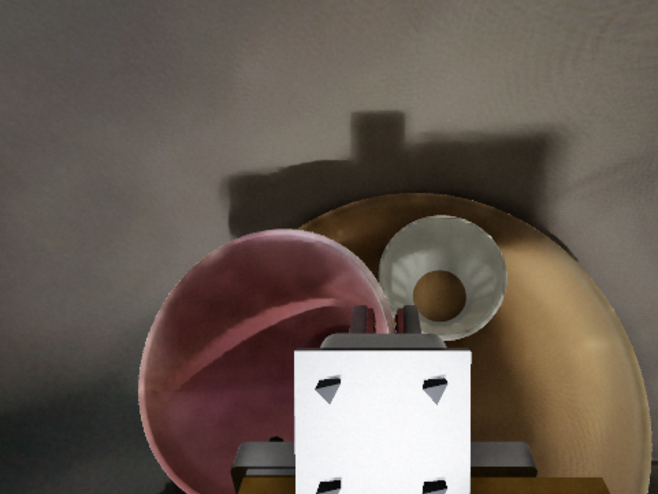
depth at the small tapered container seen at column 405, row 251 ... 246 mm
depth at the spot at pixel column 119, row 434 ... 280 mm
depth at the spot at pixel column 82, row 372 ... 264 mm
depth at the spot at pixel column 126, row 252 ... 252 mm
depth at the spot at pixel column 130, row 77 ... 173 mm
